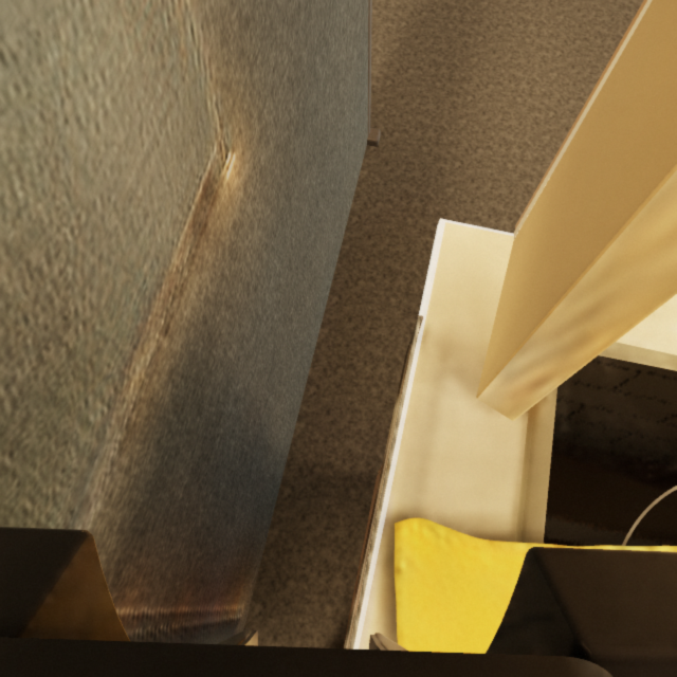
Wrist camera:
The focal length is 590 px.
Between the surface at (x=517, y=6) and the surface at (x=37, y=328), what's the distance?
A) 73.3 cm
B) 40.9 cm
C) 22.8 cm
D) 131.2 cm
D
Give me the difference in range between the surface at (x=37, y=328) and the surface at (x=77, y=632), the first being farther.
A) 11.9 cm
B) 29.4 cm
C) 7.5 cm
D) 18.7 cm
D
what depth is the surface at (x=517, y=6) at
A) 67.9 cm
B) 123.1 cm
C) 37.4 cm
B
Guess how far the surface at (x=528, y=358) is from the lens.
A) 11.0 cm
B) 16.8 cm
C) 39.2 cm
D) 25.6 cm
B
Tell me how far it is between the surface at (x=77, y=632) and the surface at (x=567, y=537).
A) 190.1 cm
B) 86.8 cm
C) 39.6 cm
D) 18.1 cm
D
